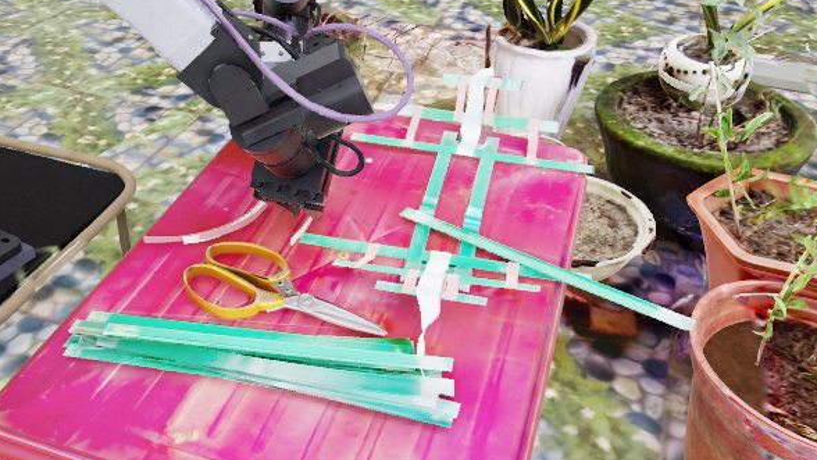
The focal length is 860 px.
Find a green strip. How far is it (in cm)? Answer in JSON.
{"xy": [278, 367], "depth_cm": 75.2}
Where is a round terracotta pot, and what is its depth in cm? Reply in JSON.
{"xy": [767, 407], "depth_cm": 113.5}
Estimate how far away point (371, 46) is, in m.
2.627
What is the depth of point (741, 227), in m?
1.389
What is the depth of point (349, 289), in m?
0.869
